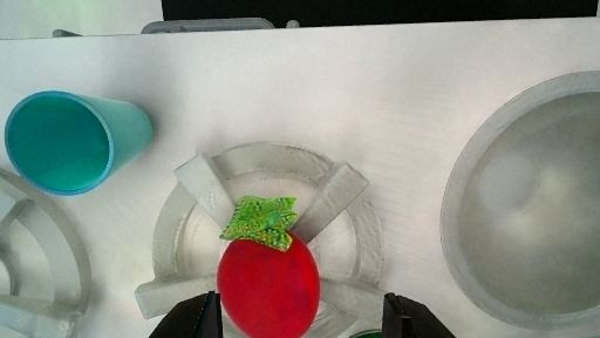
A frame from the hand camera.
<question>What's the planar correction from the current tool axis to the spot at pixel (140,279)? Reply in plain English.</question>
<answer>To center the spot at pixel (140,279) on the tool axis, the gripper moves 95 millimetres to the left and 37 millimetres down.</answer>
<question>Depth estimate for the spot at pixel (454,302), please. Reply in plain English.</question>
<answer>Approximately 215 millimetres.</answer>
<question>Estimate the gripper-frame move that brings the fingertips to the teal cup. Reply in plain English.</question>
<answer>Roughly 107 millimetres to the left, 46 millimetres up and 57 millimetres forward.</answer>
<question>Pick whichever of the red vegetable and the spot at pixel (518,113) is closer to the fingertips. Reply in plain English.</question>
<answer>My pick is the red vegetable.</answer>
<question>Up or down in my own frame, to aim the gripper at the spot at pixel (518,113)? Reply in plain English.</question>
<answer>In the end effector's frame, pointing straight at the spot at pixel (518,113) requires the gripper to move up.</answer>
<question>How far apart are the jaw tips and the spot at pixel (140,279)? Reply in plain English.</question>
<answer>131 millimetres in a straight line.</answer>
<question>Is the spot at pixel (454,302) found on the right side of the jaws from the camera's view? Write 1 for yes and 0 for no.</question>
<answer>1</answer>
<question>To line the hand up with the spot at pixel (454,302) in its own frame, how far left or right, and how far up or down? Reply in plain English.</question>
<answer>The sideways and vertical offset from the gripper's axis to the spot at pixel (454,302) is 97 millimetres to the right and 59 millimetres down.</answer>
